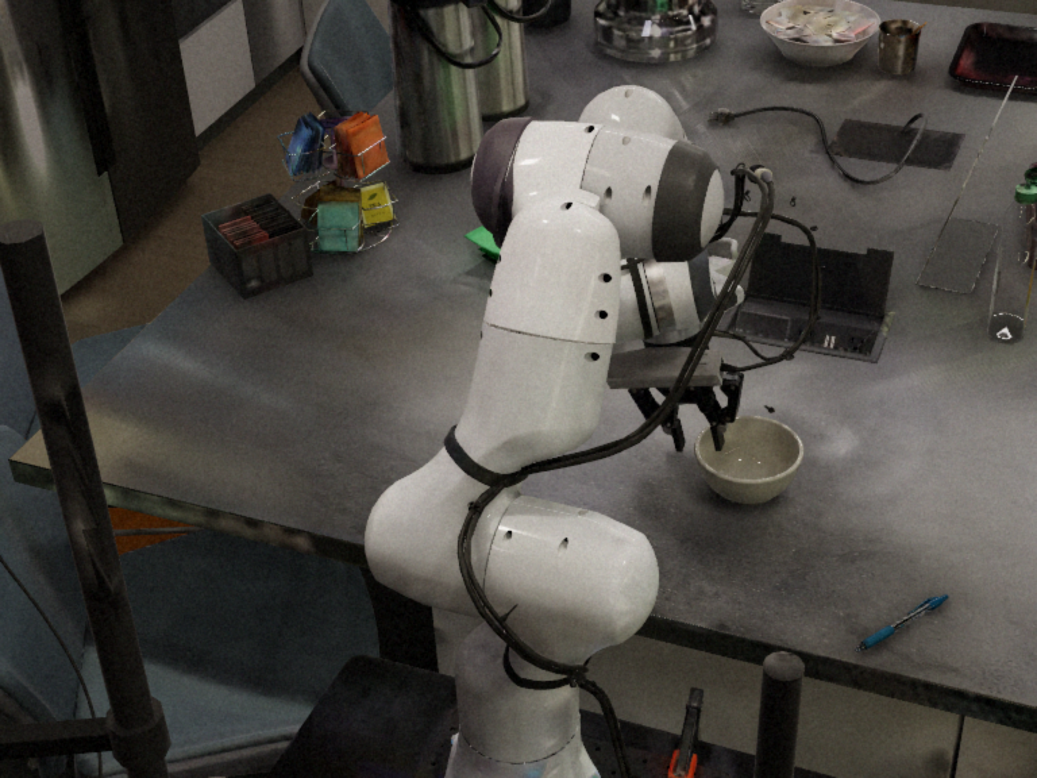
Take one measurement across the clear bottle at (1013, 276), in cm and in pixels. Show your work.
Actual size ~ 23.8 cm
Opposite edges: (1005, 341), (1028, 169)
Size in the image = sqrt((1028 - 1005)**2 + (341 - 169)**2) = 174 px
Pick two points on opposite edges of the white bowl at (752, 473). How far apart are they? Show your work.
Actual size ~ 12.5 cm
Opposite edges: (696, 460), (801, 460)
Size in the image = 801 - 696 = 105 px
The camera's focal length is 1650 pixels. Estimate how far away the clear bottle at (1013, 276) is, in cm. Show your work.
Distance = focal length * actual size / size in the image = 1650 * 23.8 / 174 = 225.7 cm
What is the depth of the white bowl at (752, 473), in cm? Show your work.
Distance = focal length * actual size / size in the image = 1650 * 12.5 / 105 = 196.4 cm
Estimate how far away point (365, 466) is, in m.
2.107
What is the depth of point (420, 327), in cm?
236.0
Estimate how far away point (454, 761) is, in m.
1.508
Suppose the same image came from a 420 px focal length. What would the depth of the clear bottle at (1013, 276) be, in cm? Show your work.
Distance = focal length * actual size / size in the image = 420 * 23.8 / 174 = 57.4 cm
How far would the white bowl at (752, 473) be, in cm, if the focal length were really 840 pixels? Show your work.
Distance = focal length * actual size / size in the image = 840 * 12.5 / 105 = 100.0 cm
